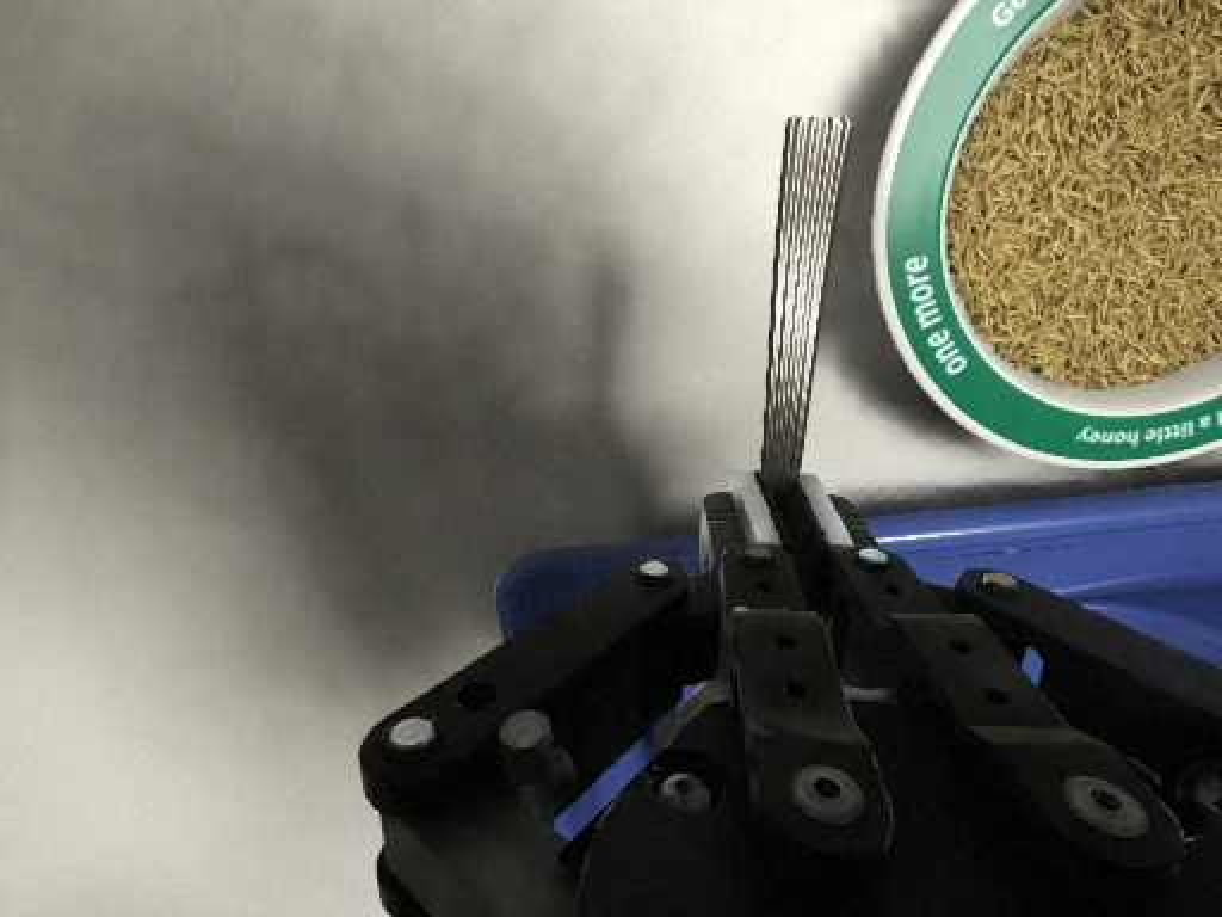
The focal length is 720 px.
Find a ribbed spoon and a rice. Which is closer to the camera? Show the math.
Ribbed spoon: pixel (803, 285), depth ≈ 14.6 cm
Rice: pixel (1034, 127), depth ≈ 21.0 cm
Depths: 14.6 < 21.0
Answer: ribbed spoon
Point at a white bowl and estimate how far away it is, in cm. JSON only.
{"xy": [977, 53], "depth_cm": 19.3}
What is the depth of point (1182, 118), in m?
0.212
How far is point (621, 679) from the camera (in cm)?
10.6
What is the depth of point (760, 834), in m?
0.068
